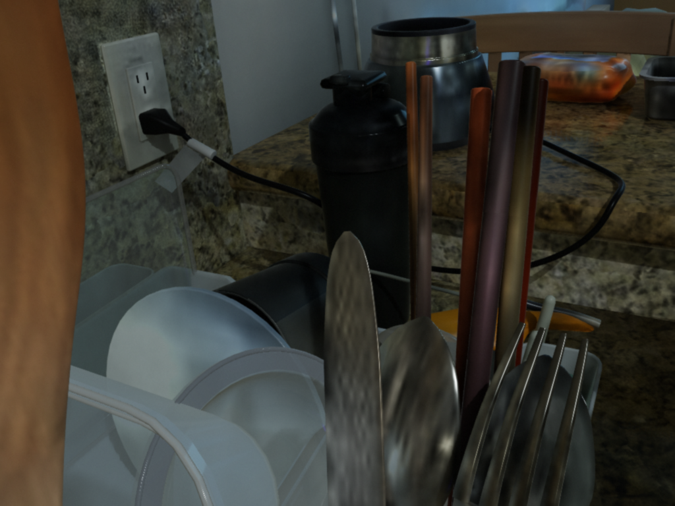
Of the chopstick at (517, 254) and the table knife at (347, 350), the more distant from the viewpoint is the chopstick.
The distance from the camera to the fork at (506, 443) is 0.162 m.
In the depth comparison of the spot at pixel (118, 169) and the spot at pixel (22, 476), the closer one is the spot at pixel (22, 476).
For the spot at pixel (539, 221) versus the spot at pixel (547, 389), closer to the camera is the spot at pixel (547, 389).
The distance separating the table knife at (347, 350) and the spot at pixel (539, 221) is roughly 0.432 m.
Along the optical axis, the spot at pixel (674, 145) lies beyond the spot at pixel (37, 223) by 0.599 m.
